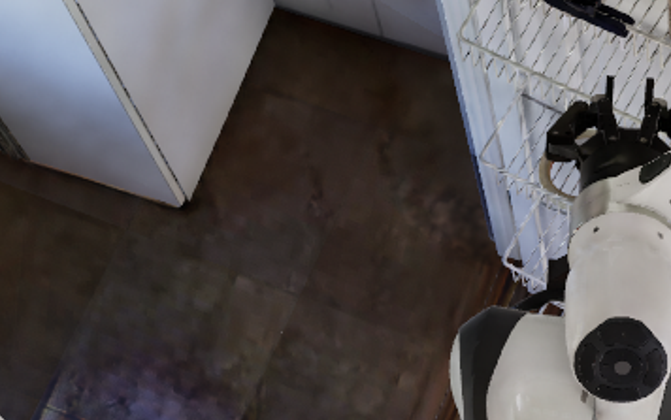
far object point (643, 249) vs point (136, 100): Point (136, 100)
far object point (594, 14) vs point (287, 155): Point (287, 155)
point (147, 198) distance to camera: 10.8 ft
